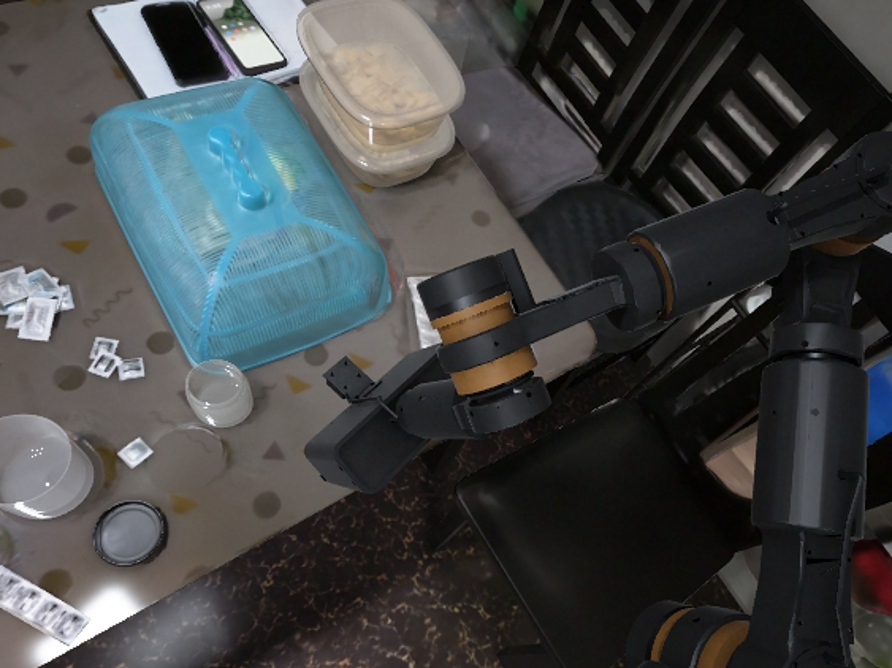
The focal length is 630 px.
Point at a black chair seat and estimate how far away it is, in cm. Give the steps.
Position in the image: (552, 523)
Opposite edges: (596, 408), (701, 586)
Size in the image = √((701 − 596)² + (586 − 408)²) = 207 px
Actual size ≈ 38.2 cm
Depth = focal length × actual size / size in the image = 630 × 38.2 / 207 = 116.3 cm
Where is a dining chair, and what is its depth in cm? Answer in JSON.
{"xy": [807, 60], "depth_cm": 112.6}
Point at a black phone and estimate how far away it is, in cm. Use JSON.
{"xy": [202, 60], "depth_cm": 97.4}
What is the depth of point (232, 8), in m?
1.030
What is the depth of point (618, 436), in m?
1.247
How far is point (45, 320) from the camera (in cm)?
78.6
